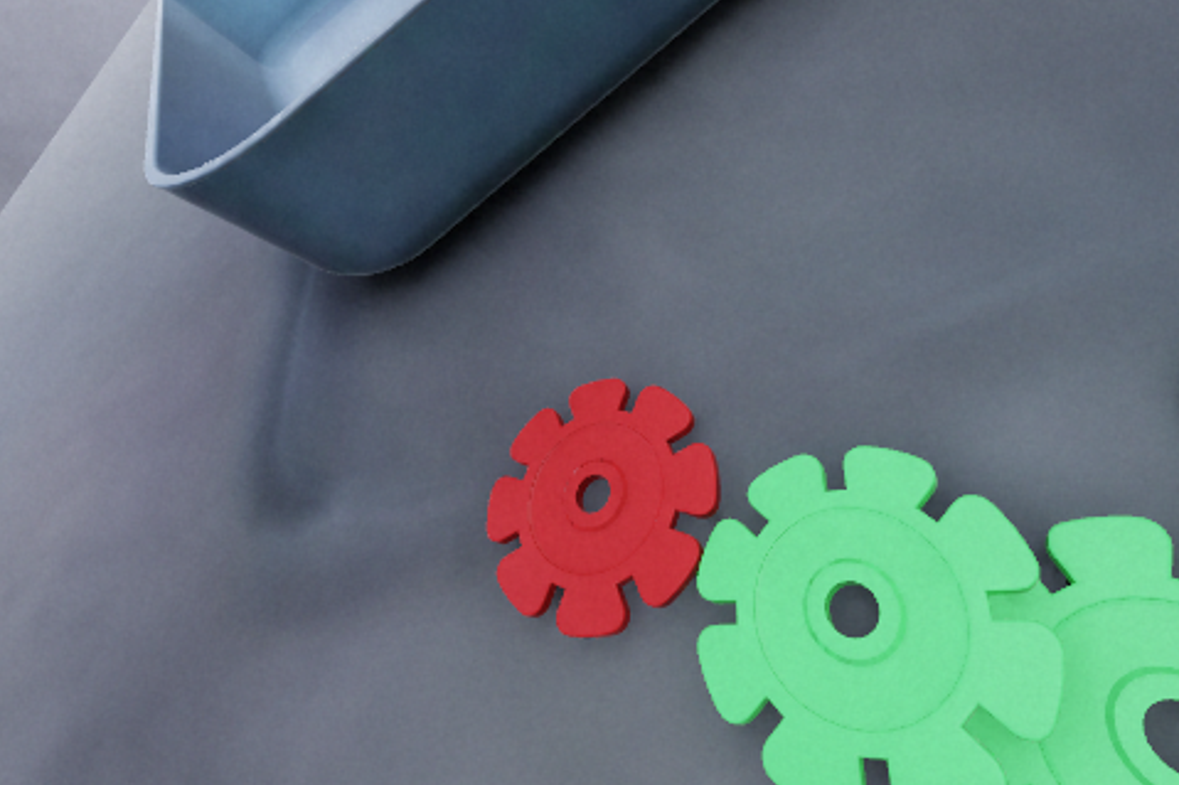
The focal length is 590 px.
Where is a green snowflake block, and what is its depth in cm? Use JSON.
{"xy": [946, 655], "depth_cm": 5.1}
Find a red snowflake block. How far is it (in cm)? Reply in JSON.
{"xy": [550, 525], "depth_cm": 7.6}
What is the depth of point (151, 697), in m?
0.093
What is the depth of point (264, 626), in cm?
9.0
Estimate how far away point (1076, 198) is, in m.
0.070
